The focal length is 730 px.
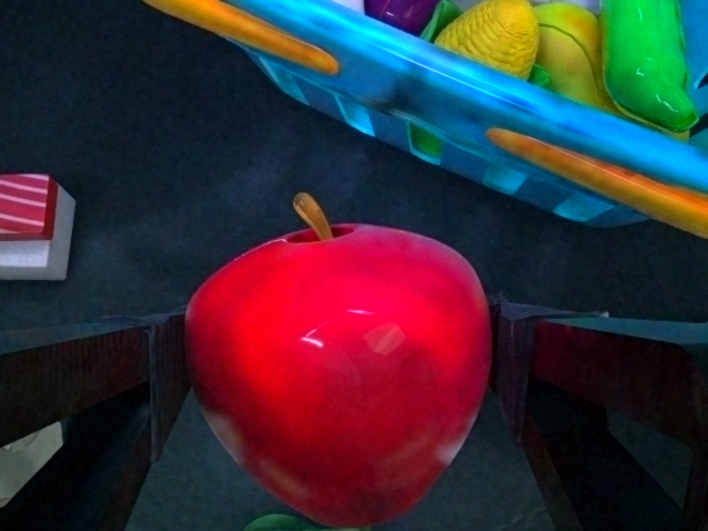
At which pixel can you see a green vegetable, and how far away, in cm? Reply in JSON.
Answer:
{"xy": [635, 54], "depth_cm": 26.3}

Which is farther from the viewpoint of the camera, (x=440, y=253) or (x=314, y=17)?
(x=314, y=17)

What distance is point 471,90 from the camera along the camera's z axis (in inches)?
7.48

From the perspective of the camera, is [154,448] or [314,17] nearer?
[154,448]

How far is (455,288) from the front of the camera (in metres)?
0.12

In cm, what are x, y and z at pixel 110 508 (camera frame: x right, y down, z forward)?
(-3.6, 3.6, 10.8)

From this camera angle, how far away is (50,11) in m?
0.35

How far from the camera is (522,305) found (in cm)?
13.4

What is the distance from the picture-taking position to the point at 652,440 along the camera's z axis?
0.30 meters

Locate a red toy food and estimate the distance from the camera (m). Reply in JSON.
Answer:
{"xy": [329, 328], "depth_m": 0.109}

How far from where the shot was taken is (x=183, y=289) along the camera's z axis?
314mm

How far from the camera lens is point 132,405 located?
125 millimetres

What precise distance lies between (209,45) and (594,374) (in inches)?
11.66

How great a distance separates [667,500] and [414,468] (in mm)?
38

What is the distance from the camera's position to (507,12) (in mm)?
258

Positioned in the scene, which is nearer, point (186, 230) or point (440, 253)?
point (440, 253)

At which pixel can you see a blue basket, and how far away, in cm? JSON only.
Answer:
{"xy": [551, 163], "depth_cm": 19.9}

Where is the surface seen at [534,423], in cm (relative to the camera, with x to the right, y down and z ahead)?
(3.0, 2.6, 12.0)

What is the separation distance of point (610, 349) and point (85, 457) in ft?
0.26

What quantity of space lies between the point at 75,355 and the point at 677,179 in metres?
0.15
